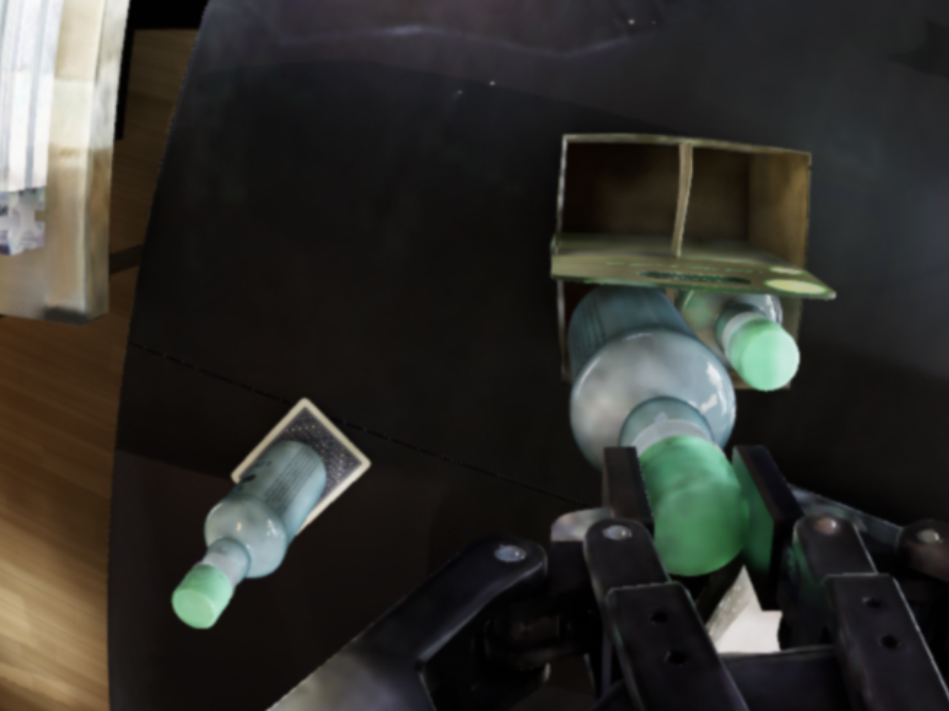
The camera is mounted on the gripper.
In the gripper's own coordinates, how far up or down is the bottle at pixel (647,379) from its approach axis (millimeters)?
14 millimeters up.
From where this photo was taken, how far away is the bottle at pixel (647,379) (millimeters)?
200 millimeters.
